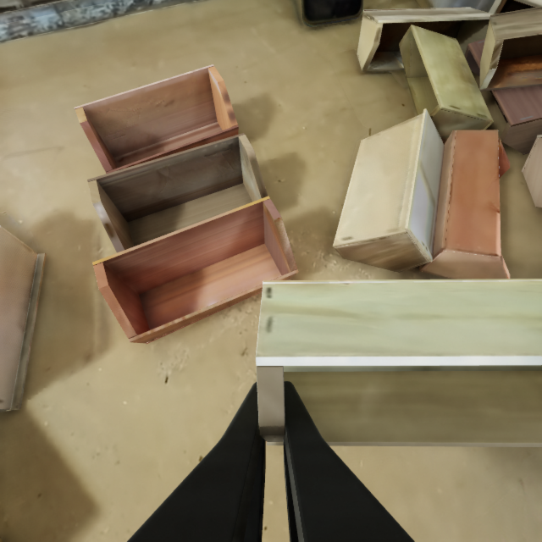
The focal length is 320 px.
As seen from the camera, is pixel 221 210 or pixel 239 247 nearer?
pixel 239 247

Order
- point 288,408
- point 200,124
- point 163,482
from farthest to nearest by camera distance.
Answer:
point 200,124
point 163,482
point 288,408

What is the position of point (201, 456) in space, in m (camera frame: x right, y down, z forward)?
(-0.046, 0.122, 0.213)

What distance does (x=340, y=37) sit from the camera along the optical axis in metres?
0.407

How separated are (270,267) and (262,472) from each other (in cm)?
18.8

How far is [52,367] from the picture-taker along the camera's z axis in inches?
9.34

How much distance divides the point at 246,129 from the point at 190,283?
0.181 m

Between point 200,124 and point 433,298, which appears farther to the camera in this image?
point 200,124

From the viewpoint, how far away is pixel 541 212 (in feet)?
0.967

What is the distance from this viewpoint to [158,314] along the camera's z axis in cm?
25.1

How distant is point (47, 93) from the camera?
0.362 meters

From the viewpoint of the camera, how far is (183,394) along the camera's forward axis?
0.229 meters

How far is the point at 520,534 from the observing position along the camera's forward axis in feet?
0.641

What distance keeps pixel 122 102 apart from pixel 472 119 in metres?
0.305

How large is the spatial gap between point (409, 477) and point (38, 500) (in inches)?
9.24

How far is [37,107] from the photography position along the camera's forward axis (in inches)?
13.92

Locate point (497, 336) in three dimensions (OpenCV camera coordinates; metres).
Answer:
(0.055, 0.016, 0.079)

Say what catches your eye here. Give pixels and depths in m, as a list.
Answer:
- pale wooden box (393, 199): 0.242 m
- red box (468, 199): 0.245 m
